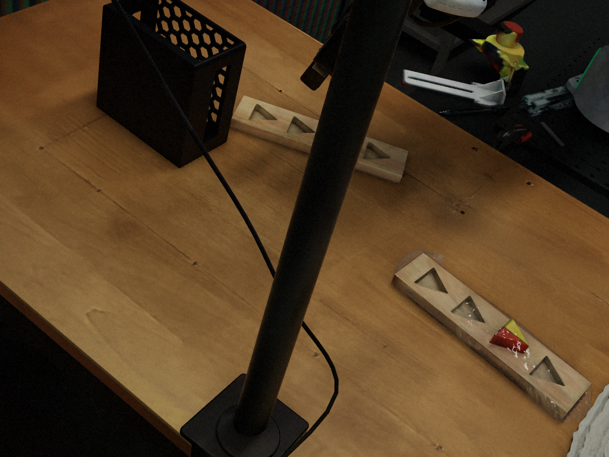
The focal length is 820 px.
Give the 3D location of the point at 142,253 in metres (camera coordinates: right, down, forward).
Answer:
(-0.159, 0.024, 0.806)

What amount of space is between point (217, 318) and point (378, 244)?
0.213 m

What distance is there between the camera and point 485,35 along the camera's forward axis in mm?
1548

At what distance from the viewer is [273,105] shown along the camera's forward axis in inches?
39.64

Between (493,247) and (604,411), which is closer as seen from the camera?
(604,411)

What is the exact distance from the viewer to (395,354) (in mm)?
788

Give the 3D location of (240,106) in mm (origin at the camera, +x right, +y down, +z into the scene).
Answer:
(-77, -147, 990)

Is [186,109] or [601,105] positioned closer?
[186,109]

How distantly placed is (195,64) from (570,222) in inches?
19.51

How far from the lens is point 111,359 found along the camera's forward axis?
71.1cm

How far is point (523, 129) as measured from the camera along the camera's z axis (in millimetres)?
1244

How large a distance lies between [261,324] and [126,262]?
248mm

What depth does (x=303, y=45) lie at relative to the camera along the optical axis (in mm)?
1149

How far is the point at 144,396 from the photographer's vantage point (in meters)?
0.693

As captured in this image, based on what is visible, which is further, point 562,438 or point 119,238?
point 119,238

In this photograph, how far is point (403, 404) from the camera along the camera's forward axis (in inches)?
29.44

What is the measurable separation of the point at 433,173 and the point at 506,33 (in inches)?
16.72
